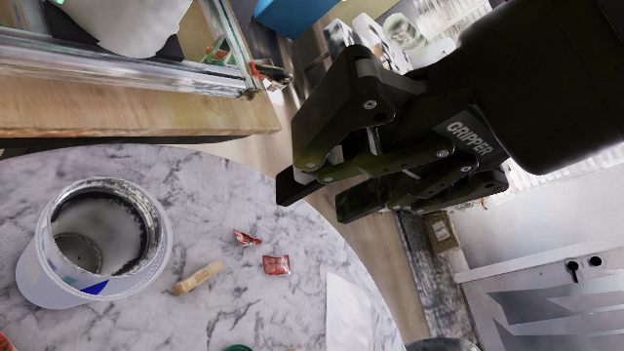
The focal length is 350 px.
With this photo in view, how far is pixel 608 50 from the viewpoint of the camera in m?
0.108

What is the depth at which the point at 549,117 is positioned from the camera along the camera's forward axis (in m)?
0.122

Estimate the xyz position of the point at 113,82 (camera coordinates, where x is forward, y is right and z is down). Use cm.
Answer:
(48.5, -27.2, -12.8)

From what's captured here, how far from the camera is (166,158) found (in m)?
0.568

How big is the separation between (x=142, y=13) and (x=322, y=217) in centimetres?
53.7

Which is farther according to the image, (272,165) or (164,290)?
(272,165)

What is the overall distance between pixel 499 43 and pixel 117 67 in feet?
1.560

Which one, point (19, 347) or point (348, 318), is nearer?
point (19, 347)

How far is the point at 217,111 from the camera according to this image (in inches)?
24.58

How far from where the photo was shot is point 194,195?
580mm

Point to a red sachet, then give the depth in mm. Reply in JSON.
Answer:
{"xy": [269, 262], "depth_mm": 633}

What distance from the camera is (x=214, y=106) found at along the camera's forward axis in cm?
62.2

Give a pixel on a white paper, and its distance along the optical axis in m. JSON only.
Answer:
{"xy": [347, 304], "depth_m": 0.753}

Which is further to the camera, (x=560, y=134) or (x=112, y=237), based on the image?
(x=112, y=237)

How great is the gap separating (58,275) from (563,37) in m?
0.403

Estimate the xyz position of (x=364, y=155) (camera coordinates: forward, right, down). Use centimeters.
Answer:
(17.3, 2.6, -1.0)

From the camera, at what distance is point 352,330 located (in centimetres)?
73.3

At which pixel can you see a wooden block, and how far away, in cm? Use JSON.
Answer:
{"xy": [214, 266], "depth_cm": 52.4}

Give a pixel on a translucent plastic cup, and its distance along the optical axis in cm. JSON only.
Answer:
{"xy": [33, 288], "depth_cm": 33.7}

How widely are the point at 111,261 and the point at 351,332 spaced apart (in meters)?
0.503

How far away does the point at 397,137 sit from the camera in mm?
160

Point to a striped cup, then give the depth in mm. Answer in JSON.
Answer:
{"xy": [118, 245], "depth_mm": 398}
